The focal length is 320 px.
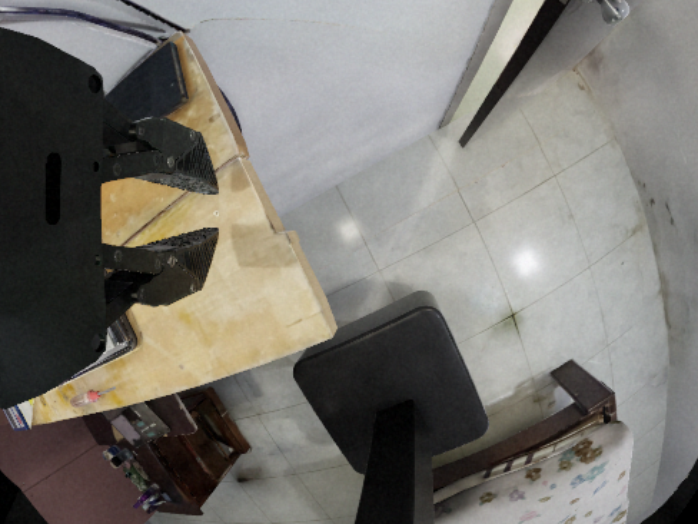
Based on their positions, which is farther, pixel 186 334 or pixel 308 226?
pixel 308 226

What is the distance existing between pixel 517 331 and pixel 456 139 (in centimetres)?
86.9

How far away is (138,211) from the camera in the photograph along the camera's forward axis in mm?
218

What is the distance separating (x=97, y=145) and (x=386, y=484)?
0.888 m

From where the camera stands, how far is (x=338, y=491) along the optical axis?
151.9 cm

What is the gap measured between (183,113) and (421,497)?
90.0 cm

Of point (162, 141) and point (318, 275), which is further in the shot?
point (318, 275)

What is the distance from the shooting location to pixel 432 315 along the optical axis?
99.5cm

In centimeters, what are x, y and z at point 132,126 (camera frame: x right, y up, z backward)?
(-7.9, 4.9, -9.0)

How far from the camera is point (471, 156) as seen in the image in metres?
1.215

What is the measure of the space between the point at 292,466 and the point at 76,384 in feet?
5.262

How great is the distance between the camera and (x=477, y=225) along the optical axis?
4.100 feet

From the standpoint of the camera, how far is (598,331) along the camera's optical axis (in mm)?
1220

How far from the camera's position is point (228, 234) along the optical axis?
0.208 meters

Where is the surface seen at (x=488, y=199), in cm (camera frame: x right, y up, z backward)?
(58.6, 24.7, -122.9)

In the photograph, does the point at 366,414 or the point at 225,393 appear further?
the point at 225,393

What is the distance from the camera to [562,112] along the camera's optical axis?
44.09 inches
